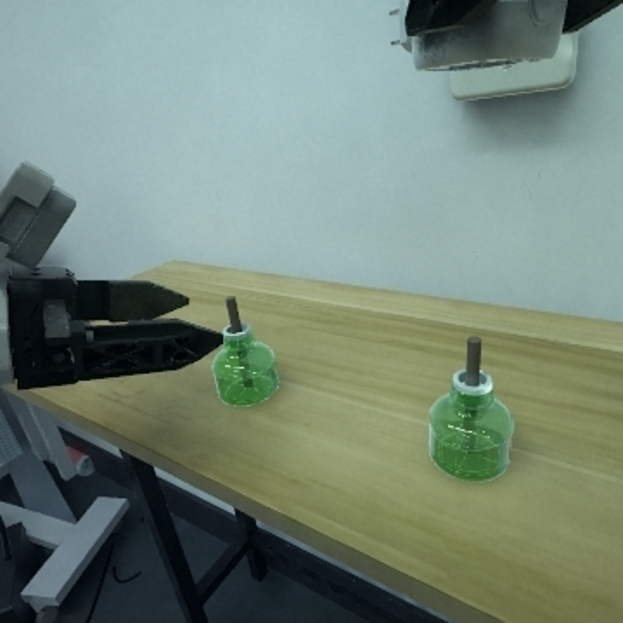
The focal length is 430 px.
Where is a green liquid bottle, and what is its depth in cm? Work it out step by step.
Location: (251, 374)
Opposite edges: (225, 297), (254, 404)
Size in pixels = √((254 - 225)² + (404 - 297)²) = 111 px
Physical size ≈ 7.8 cm
Distance = focal length × physical size / size in pixels = 430 × 7.8 / 111 = 30.2 cm
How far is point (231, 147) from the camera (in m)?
0.519
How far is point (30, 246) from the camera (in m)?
0.213
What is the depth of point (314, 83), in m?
0.433
